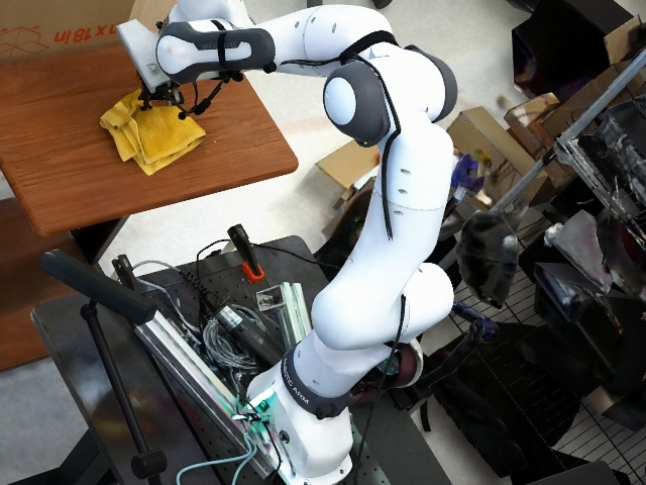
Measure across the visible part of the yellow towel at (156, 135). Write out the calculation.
Actual span ≈ 14.4 cm
Edges: (130, 94), (173, 160)
Apparent span = √((173 − 130)² + (160 − 94)²) = 79 px
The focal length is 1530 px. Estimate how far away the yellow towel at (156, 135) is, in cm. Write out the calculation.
Distance from the camera = focal length × actual span / apparent span = 1530 × 14.4 / 79 = 278.9 cm
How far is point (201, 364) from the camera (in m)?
2.549
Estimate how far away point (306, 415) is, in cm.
245.5
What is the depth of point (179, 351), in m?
2.542
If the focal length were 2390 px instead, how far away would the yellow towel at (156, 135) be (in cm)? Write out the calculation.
Distance from the camera = focal length × actual span / apparent span = 2390 × 14.4 / 79 = 435.6 cm
